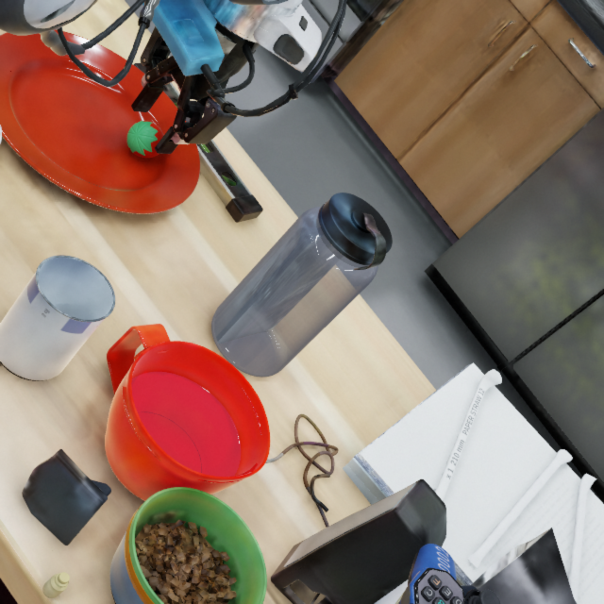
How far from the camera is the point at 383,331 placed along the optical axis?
1309 millimetres

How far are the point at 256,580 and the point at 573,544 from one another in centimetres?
40.7

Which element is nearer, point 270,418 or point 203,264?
point 270,418

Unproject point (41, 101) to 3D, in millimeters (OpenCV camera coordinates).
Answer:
(-275, -213, 1188)

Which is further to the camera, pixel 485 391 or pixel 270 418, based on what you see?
pixel 485 391

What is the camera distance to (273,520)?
1.03 metres

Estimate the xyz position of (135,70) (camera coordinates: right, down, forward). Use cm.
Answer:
(-19.2, -26.7, 129.1)

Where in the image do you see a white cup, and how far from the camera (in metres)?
[55, 314], 0.898 metres

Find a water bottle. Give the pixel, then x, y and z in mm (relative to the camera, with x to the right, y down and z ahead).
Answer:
(314,271), at (12, -28, 1025)

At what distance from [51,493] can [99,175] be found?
1.373 feet

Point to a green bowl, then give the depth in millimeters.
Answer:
(255,582), 900 millimeters

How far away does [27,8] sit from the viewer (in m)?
0.60

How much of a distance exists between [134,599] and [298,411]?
0.34 metres

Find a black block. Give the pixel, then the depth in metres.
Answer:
[61,492], 0.855 metres

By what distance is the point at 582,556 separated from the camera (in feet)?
3.80

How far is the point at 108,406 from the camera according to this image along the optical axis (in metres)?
0.99

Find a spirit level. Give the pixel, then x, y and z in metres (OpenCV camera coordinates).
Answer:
(211,169), at (-0.102, -0.151, 1.274)

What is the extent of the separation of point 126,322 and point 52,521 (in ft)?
0.82

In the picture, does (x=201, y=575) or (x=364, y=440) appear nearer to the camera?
(x=201, y=575)

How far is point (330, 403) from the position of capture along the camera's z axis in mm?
1175

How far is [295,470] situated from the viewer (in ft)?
3.56

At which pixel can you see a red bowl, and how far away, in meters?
(174, 408), 0.979 meters

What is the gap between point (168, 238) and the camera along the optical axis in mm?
1182
